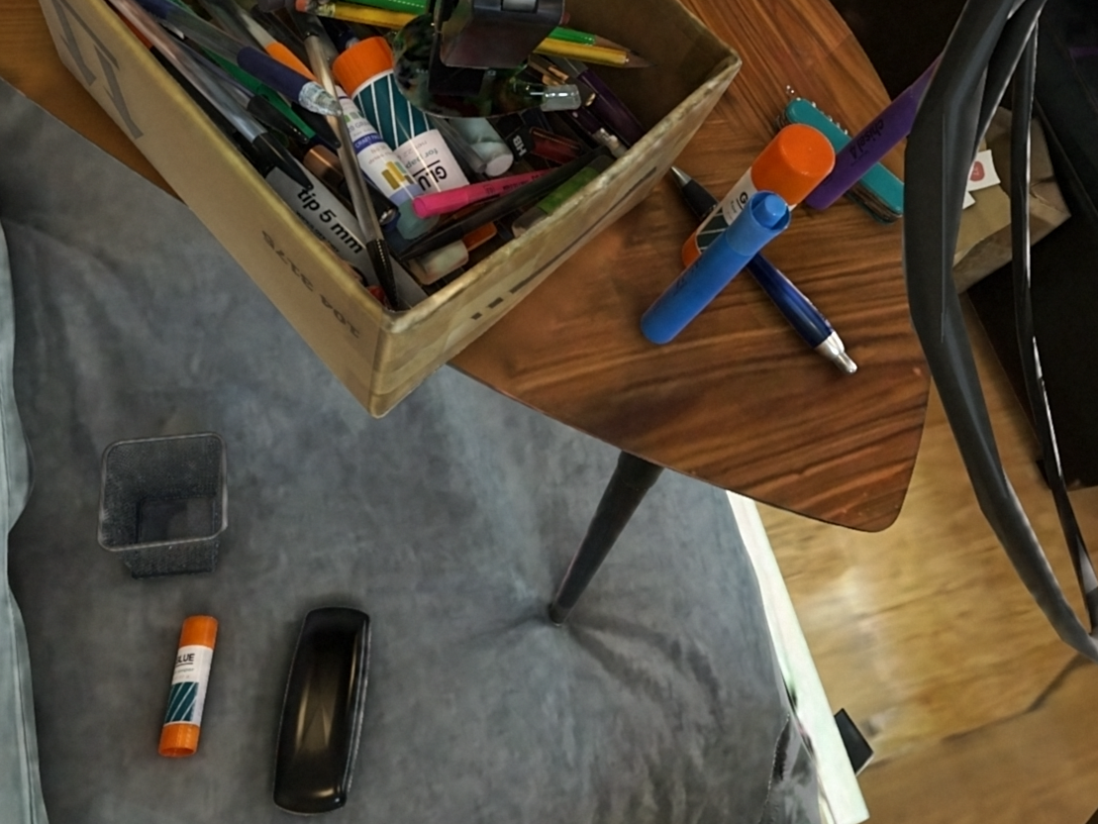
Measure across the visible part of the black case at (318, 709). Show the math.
Physical span ≈ 6.5 cm
Endpoints: (284, 704), (362, 717)
Span in pixels = sqrt((362 - 284)^2 + (717 - 704)^2) = 79 px
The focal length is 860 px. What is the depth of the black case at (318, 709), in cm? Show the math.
Distance = focal length * physical span / span in pixels = 860 * 6.5 / 79 = 70.8 cm
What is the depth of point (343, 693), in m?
0.717
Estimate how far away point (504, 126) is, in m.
0.440
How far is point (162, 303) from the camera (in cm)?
84.8
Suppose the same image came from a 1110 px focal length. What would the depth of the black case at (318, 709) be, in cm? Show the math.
Distance = focal length * physical span / span in pixels = 1110 * 6.5 / 79 = 91.3 cm
